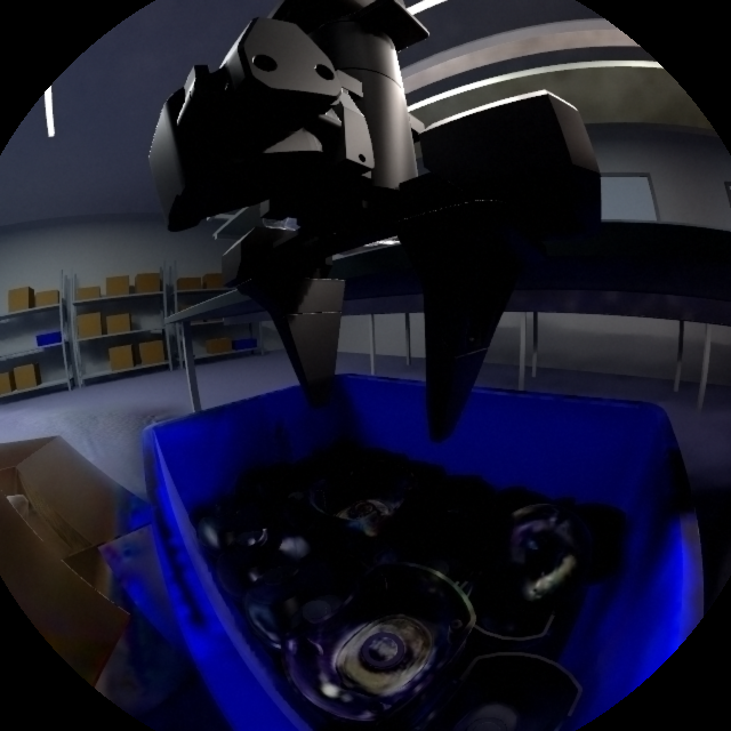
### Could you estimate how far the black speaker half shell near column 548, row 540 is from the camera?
I'd say 5in.

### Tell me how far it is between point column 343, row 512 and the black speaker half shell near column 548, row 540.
Around 6in.

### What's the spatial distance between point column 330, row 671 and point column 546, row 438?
They're about 12in apart.

